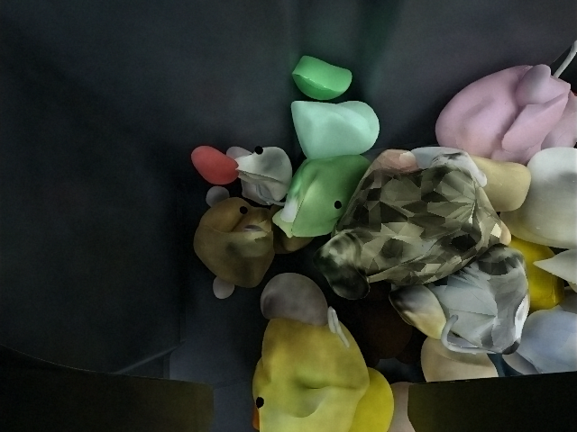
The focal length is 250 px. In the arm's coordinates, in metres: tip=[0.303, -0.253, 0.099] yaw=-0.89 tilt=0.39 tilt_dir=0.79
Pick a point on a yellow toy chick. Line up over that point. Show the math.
Yellow toy chick: pixel (322, 376)
Where the gripper would land: (309, 386)
Gap right in the picture ≈ 0.004 m
Gap up in the picture ≈ 0.005 m
Picture right, in the arm's axes = (cos(yaw), sin(yaw)) = (cos(-0.89), sin(-0.89)) = (0.629, -0.777)
Picture up, in the arm's axes = (-sin(yaw), cos(yaw)) = (0.777, 0.629)
Move = gap right · picture right + gap up · picture up = 0.004 · (0.629, -0.777) + 0.005 · (0.777, 0.629) = (0.006, 0.000) m
Target = tip + move = (0.303, -0.253) + (0.006, 0.000) = (0.309, -0.253) m
Length of the move = √(0.006² + 0.000²) = 0.006 m
Lined up before moving (within 0.02 m)? 0.006 < 0.02, so yes
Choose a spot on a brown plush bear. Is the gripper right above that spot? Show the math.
Brown plush bear: pixel (226, 240)
Where the gripper would land: (309, 386)
Gap right in the picture ≈ -0.034 m
Gap up in the picture ≈ 0.055 m
Picture right, in the arm's axes = (cos(yaw), sin(yaw)) = (cos(-0.89), sin(-0.89)) = (0.629, -0.777)
Picture up, in the arm's axes = (-sin(yaw), cos(yaw)) = (0.777, 0.629)
Move = gap right · picture right + gap up · picture up = -0.034 · (0.629, -0.777) + 0.055 · (0.777, 0.629) = (0.021, 0.061) m
Target = tip + move = (0.303, -0.253) + (0.021, 0.061) = (0.324, -0.192) m
Length of the move = √(0.021² + 0.061²) = 0.065 m
Lined up (within 0.02 m)? 0.065 ≥ 0.02, so no
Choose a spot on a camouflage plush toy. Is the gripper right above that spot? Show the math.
Camouflage plush toy: pixel (390, 221)
Where the gripper would land: (309, 386)
Gap right in the picture ≈ 0.027 m
Gap up in the picture ≈ 0.057 m
Picture right, in the arm's axes = (cos(yaw), sin(yaw)) = (cos(-0.89), sin(-0.89)) = (0.629, -0.777)
Picture up, in the arm's axes = (-sin(yaw), cos(yaw)) = (0.777, 0.629)
Move = gap right · picture right + gap up · picture up = 0.027 · (0.629, -0.777) + 0.057 · (0.777, 0.629) = (0.061, 0.015) m
Target = tip + move = (0.303, -0.253) + (0.061, 0.015) = (0.364, -0.238) m
Length of the move = √(0.061² + 0.015²) = 0.063 m
Lined up (within 0.02 m)? 0.063 ≥ 0.02, so no
